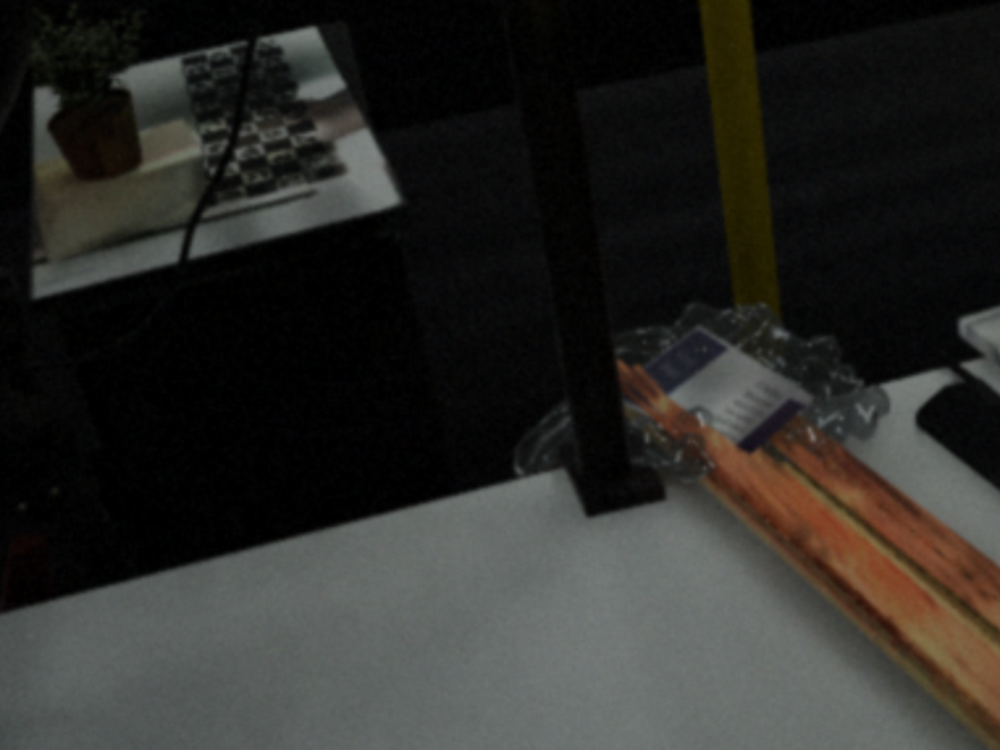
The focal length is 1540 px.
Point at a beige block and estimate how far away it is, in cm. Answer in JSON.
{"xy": [174, 153], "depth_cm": 105.4}
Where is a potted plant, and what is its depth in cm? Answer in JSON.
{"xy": [114, 140], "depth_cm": 101.3}
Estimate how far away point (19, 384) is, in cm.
90.2
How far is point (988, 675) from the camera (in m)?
0.576
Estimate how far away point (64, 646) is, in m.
0.676
